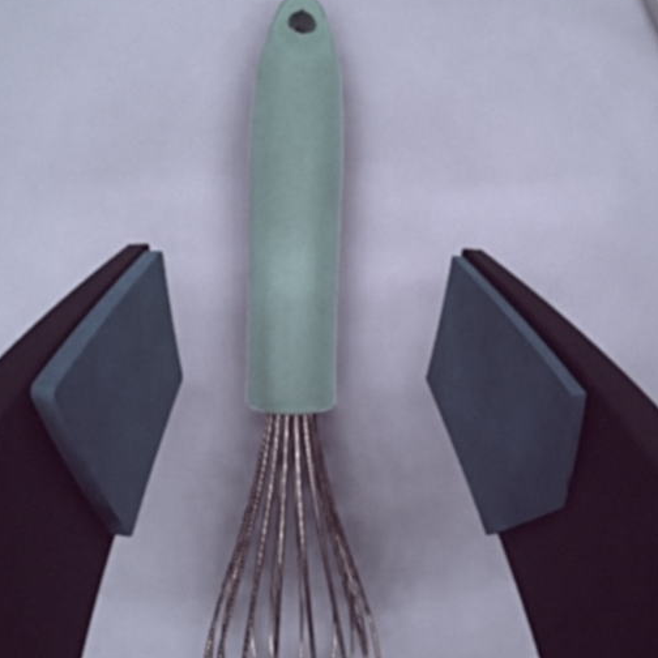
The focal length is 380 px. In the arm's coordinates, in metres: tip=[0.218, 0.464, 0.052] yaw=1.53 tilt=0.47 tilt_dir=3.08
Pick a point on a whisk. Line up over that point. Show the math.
Whisk: pixel (299, 109)
Going straight down, the gripper lands at: (303, 317)
Error right in the picture ≈ -0.002 m
Error up in the picture ≈ 0.051 m
Picture right, in the arm's axes = (cos(yaw), sin(yaw)) = (cos(1.53), sin(1.53)) = (0.041, 0.999)
Picture up, in the arm's axes = (-sin(yaw), cos(yaw)) = (-0.999, 0.041)
Move = error right × picture right + error up × picture up = -0.002 × (0.041, 0.999) + 0.051 × (-0.999, 0.041) = (-0.051, 0.000) m
Target = tip + move = (0.218, 0.464) + (-0.051, 0.000) = (0.167, 0.464) m
Distance to move = √((-0.051)² + 0.000²) = 0.051 m
Lined up before the move (within 0.02 m)? 0.051 ≥ 0.02, so no
